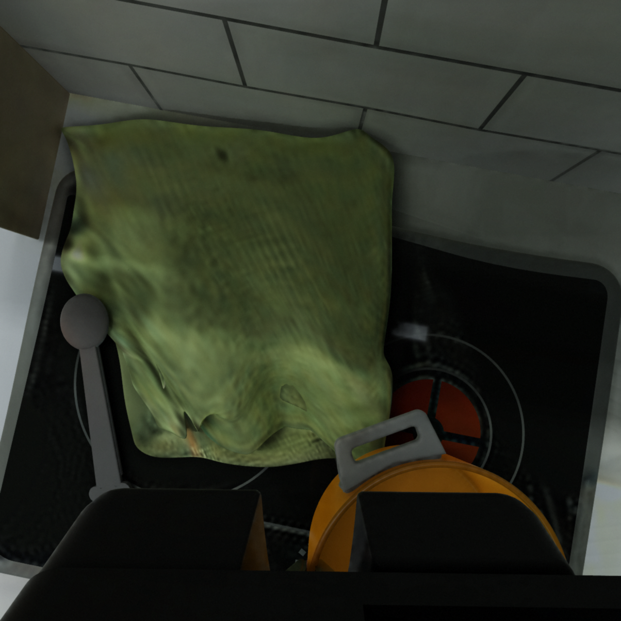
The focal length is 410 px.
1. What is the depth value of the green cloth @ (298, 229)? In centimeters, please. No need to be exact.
19
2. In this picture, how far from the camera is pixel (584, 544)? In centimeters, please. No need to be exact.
19
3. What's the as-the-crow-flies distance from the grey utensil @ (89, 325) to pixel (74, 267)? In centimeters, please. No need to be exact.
3
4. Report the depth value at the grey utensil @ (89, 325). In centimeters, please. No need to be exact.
19
